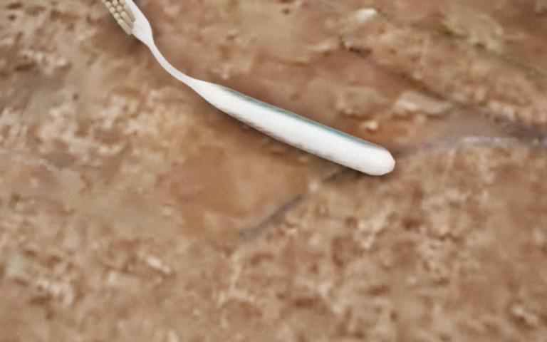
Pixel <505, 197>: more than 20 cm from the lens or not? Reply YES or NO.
YES
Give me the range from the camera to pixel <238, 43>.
Somewhere near 28.3 cm.
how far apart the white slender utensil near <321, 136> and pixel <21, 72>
About 12.3 cm.
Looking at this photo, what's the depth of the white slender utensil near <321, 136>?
Estimated at 25.4 cm.
